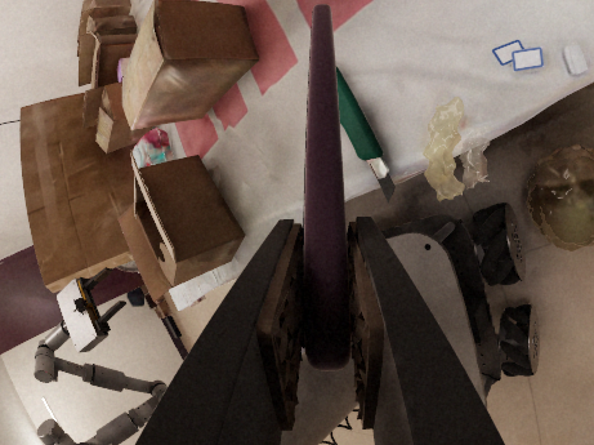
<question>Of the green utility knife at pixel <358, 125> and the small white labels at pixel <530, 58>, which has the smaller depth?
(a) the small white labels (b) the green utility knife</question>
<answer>a</answer>
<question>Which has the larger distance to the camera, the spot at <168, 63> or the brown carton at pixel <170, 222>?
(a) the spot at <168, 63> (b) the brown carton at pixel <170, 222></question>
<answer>b</answer>
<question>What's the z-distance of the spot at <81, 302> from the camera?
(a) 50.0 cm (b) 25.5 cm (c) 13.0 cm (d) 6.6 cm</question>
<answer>a</answer>
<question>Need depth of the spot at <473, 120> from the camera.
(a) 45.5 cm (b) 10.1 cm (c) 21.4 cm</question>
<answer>c</answer>
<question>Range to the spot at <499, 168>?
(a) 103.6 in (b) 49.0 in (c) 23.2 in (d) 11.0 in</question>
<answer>c</answer>
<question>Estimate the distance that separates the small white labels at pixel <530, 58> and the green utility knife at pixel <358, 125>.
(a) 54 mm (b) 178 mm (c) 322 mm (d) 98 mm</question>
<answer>b</answer>
